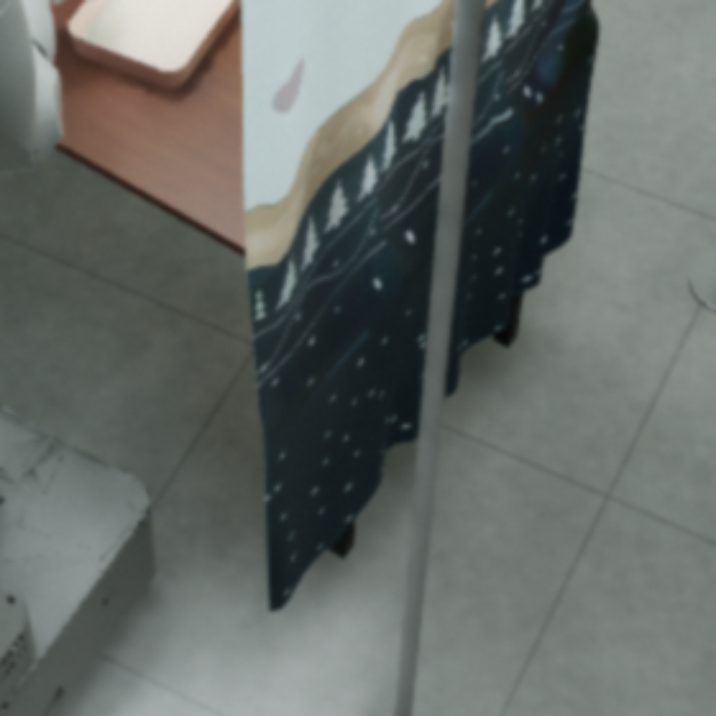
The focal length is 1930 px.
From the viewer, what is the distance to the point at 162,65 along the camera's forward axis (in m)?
2.572

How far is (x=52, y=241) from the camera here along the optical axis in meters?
3.334

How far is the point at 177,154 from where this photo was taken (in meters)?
2.491

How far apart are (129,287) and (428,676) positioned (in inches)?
33.80

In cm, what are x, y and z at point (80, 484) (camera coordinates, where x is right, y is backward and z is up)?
(-39.8, -277.6, -18.2)

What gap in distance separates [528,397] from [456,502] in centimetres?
23.2

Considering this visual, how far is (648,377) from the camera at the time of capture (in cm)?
320.3

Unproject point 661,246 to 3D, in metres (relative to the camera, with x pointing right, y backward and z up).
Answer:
(0.521, -3.354, 0.192)

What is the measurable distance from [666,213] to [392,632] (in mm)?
943

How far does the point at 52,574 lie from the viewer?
8.839 feet

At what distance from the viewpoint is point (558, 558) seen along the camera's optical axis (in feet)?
9.885

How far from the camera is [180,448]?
3107mm

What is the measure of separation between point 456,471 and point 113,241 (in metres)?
0.734

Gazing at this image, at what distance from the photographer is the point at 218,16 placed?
8.608ft

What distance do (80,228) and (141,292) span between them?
0.179 meters

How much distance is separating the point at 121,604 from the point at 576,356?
34.92 inches

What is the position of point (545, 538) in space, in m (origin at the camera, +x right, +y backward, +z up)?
(0.290, -3.032, -0.278)

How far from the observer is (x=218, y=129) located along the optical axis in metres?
2.517
